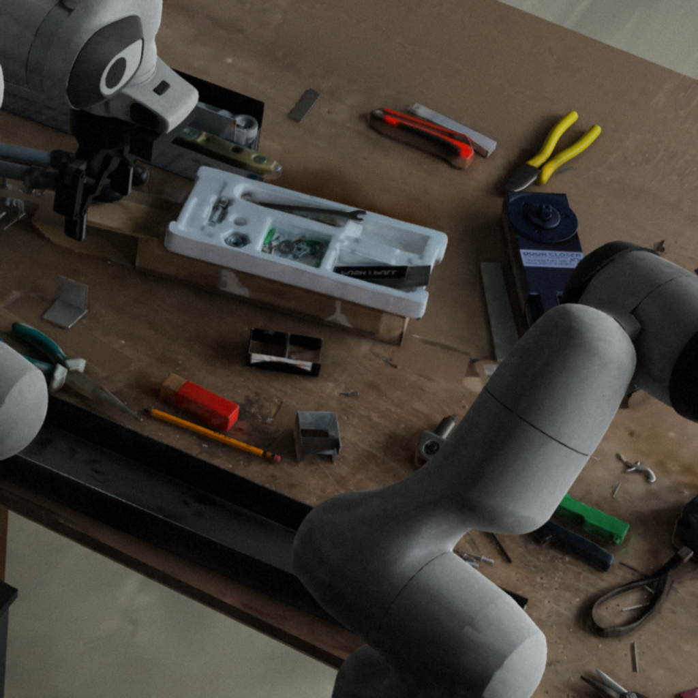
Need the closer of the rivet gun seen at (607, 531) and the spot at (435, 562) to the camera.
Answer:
spot at (435, 562)
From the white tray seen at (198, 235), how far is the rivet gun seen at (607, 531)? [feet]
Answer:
2.0
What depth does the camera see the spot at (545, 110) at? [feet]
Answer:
9.9
